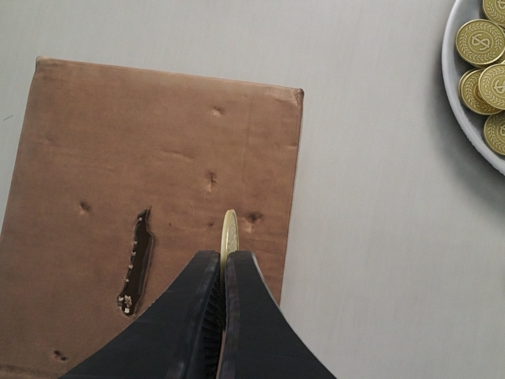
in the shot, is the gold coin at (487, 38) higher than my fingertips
yes

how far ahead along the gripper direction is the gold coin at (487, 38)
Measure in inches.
8.4

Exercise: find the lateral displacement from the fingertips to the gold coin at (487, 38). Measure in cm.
17.6 to the right

